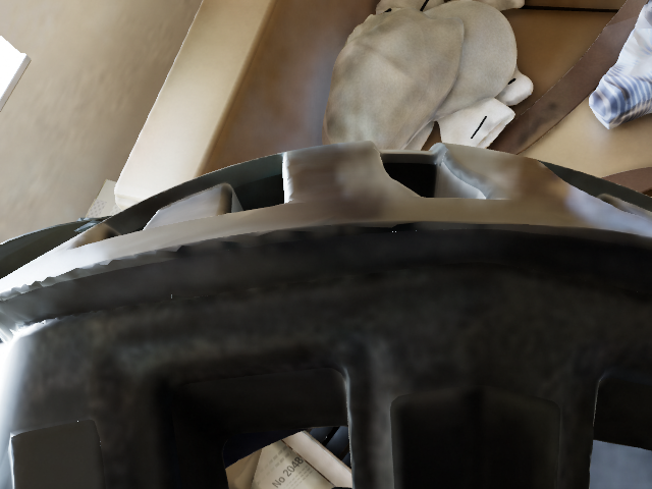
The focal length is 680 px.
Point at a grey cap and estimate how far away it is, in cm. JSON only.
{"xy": [440, 46], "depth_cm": 84.4}
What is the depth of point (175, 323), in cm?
8.7
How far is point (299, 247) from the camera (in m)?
0.081
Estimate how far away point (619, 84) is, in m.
0.780
